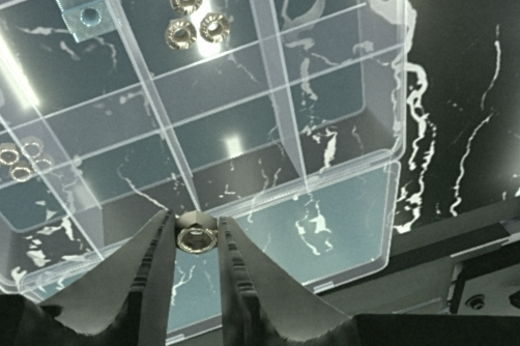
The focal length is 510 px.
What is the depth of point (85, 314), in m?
0.072
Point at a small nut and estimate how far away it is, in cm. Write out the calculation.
Pixel: (183, 222)
Opposite edges: (174, 232), (217, 232)
Size in pixels = 217 - 174 = 43 px
Actual size: about 1.2 cm
Depth = focal length * actual size / size in pixels = 510 * 1.2 / 43 = 14.2 cm
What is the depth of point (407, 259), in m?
0.388
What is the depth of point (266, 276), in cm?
9.5
